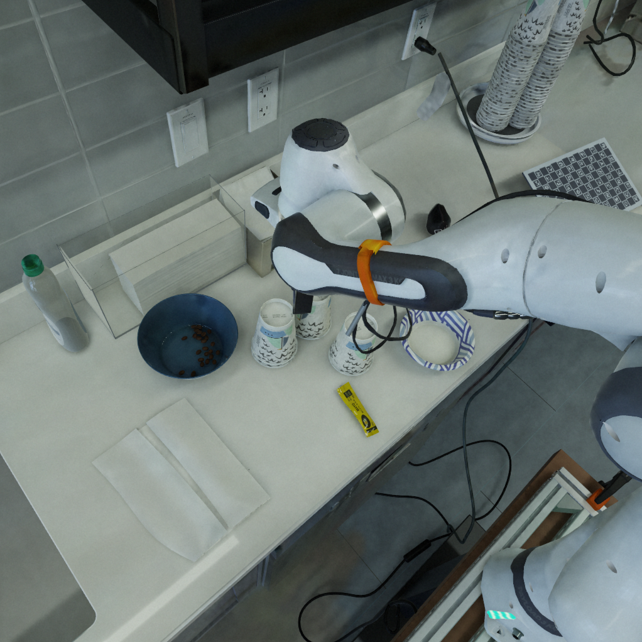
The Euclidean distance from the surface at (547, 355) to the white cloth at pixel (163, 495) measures 172 centimetres.
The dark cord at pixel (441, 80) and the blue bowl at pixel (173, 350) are 83 centimetres apart.
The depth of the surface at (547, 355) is 212 centimetres.
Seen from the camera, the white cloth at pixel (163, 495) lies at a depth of 86 centimetres.
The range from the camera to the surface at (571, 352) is 214 centimetres.
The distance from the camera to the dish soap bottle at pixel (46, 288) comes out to 83 centimetres.
